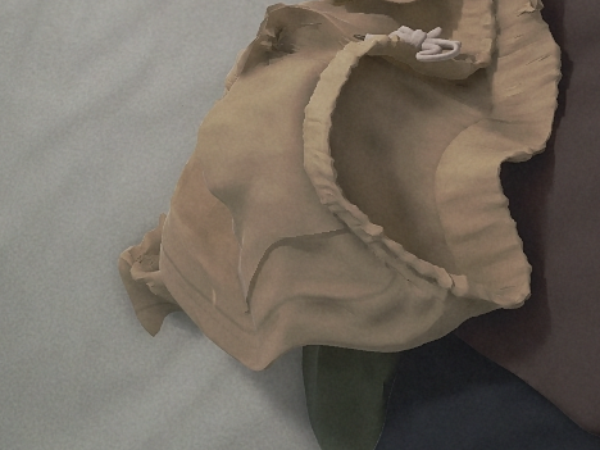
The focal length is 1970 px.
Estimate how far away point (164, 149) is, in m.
1.224
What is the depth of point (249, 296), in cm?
106.9
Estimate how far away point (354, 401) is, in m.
1.088
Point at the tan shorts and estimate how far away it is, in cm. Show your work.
Position in the image: (344, 99)
Endpoints: (227, 76), (522, 249)
Apparent span = sqrt((522 - 227)**2 + (249 - 76)**2) = 342 px
Real span ~ 18.5 cm
Distance from the camera = focal length * real span / apparent span = 1970 * 18.5 / 342 = 106.6 cm
